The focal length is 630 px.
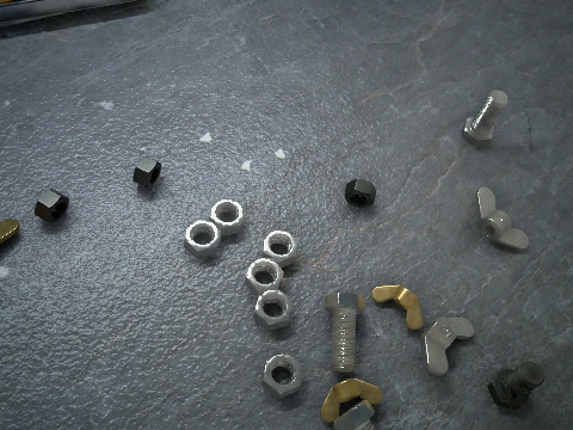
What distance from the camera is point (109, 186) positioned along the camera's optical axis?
46.7 centimetres

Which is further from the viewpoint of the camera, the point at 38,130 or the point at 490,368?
the point at 38,130

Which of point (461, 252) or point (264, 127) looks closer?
point (461, 252)

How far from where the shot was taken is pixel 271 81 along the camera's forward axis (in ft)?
1.777

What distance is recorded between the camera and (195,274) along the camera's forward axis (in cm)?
43.9

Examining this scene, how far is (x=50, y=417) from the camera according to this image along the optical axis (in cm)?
37.9

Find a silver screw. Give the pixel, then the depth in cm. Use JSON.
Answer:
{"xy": [343, 346], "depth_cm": 40.8}

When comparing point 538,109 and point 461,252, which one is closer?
point 461,252

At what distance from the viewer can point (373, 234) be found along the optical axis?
47.5 centimetres

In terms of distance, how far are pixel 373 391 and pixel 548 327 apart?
14.7cm

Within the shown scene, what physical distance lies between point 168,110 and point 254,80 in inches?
3.15

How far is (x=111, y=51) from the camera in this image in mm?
536

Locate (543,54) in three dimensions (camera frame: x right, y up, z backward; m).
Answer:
(0.245, 0.153, -0.605)

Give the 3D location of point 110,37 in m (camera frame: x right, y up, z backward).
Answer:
(-0.152, 0.153, -0.544)

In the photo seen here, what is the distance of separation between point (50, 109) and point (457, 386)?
367 mm

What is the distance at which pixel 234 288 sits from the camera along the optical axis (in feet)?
1.436

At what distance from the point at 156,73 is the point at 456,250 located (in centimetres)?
28.3

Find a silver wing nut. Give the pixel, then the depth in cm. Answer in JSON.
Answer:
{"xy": [453, 326], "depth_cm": 43.5}

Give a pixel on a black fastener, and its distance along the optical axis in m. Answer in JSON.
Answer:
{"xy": [57, 201], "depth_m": 0.431}

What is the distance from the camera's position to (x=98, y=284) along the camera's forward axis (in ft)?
1.398
